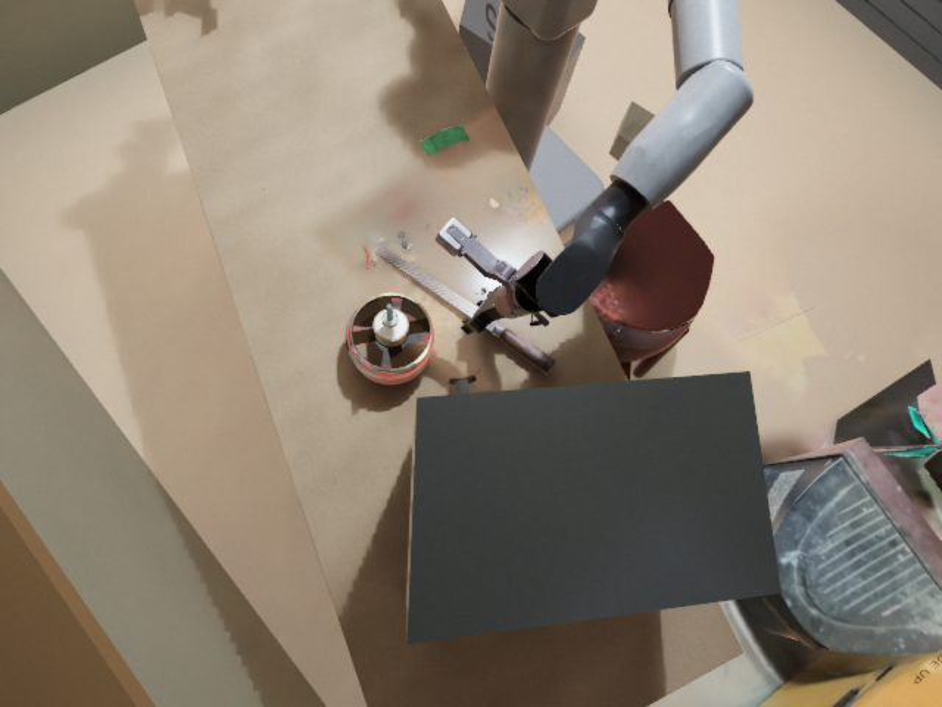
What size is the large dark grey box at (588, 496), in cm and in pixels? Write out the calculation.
Actual size ~ 41.0 cm
Opposite edges: (409, 521), (763, 473)
Apparent size = sqrt((763 - 409)**2 + (521 - 473)**2) = 357 px
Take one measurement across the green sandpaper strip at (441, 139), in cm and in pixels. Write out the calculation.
Actual size ~ 9.5 cm
Opposite edges: (422, 147), (465, 131)
Apparent size = sqrt((465 - 422)**2 + (147 - 131)**2) = 46 px
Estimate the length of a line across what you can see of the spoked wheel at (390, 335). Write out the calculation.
Actual size ~ 13.9 cm
Opposite edges: (390, 293), (390, 373)
Apparent size = 373 - 293 = 80 px
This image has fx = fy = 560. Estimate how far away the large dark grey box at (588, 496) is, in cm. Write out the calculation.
Distance = focal length * actual size / apparent size = 560 * 41.0 / 357 = 64.3 cm
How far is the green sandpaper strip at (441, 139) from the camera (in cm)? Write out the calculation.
Distance = focal length * actual size / apparent size = 560 * 9.5 / 46 = 115.7 cm
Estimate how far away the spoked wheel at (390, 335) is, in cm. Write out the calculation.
Distance = focal length * actual size / apparent size = 560 * 13.9 / 80 = 97.3 cm
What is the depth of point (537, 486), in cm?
61.7
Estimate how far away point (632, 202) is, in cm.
73.9
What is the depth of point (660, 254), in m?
1.478
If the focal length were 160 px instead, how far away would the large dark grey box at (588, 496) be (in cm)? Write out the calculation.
Distance = focal length * actual size / apparent size = 160 * 41.0 / 357 = 18.4 cm
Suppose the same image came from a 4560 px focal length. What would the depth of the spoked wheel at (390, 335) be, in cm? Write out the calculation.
Distance = focal length * actual size / apparent size = 4560 * 13.9 / 80 = 792.3 cm
